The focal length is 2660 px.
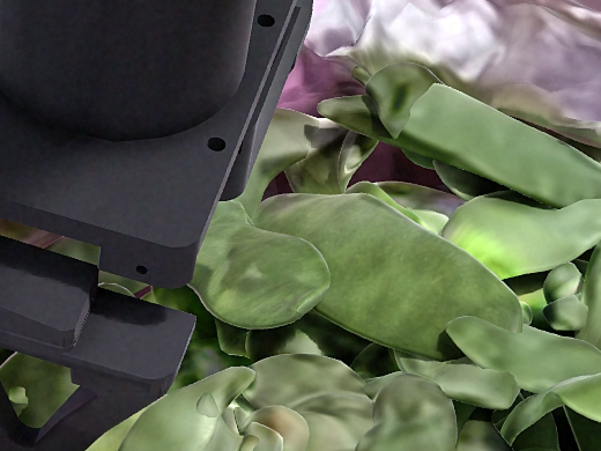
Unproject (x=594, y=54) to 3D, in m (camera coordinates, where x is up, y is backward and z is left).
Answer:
(0.045, -0.707, -0.078)

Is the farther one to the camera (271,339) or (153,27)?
(271,339)

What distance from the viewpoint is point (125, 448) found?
0.614 metres

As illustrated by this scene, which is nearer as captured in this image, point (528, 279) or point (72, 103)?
point (72, 103)

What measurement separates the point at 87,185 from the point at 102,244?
0.013m

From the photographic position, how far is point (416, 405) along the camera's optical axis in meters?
0.626

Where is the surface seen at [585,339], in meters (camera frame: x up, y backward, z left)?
(-0.028, -0.650, -0.069)

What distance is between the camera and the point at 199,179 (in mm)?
545

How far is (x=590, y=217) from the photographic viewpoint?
679 millimetres

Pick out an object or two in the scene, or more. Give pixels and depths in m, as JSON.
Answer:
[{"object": "green pod", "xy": [536, 159], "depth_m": 0.697}]

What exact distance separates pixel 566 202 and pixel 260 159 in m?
0.090

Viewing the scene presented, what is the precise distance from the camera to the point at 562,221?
68.3 cm

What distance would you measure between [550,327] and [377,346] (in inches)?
1.72

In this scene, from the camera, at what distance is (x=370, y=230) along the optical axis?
672 mm

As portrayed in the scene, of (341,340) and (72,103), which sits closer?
(72,103)

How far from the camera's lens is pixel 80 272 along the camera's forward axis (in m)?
0.553

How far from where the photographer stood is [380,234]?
2.198ft

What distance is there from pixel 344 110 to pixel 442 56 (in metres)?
0.030
